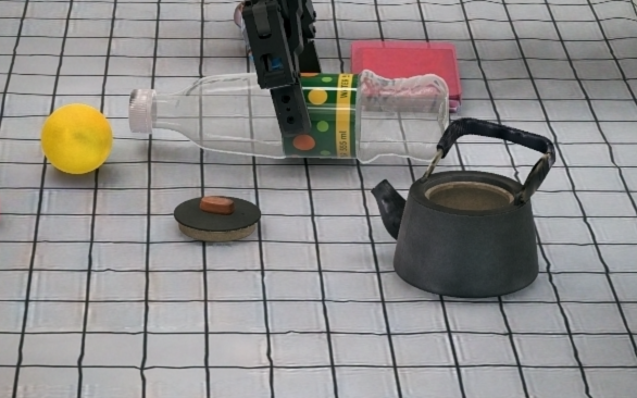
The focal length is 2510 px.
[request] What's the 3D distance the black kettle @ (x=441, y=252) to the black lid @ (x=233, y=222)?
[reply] approximately 16 centimeters
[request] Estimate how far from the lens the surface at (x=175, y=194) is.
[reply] approximately 178 centimeters
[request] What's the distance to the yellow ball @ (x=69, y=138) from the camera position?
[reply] approximately 178 centimeters
